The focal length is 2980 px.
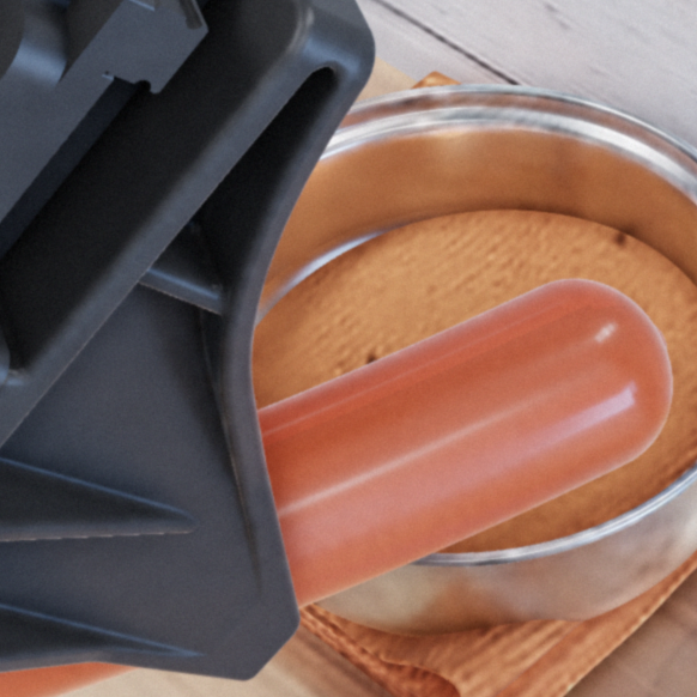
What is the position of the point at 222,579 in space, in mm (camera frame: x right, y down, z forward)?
(-16, 29, 376)

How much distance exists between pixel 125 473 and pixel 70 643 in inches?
1.05

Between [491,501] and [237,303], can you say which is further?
[491,501]

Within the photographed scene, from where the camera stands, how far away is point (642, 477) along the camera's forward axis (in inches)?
18.28

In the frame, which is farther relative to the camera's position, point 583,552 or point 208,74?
point 583,552

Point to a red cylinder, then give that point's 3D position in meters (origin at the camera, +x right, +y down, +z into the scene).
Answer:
[571, 404], at (0.029, 0.007, 0.389)

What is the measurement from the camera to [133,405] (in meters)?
0.347

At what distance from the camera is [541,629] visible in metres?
0.444

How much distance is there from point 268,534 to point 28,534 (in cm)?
4.0

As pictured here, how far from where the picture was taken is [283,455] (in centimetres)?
38.5

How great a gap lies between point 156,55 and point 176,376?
0.063m

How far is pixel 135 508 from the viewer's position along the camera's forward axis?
0.358m

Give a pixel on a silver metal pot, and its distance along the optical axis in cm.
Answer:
(508,134), 49.0 cm

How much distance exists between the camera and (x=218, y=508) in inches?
14.39

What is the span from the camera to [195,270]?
1.060ft

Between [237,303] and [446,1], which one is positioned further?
[446,1]

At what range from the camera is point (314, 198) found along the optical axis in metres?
0.491

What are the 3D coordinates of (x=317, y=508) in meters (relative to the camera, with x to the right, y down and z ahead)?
(-0.004, 0.021, 0.383)

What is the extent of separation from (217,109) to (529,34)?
0.698 feet
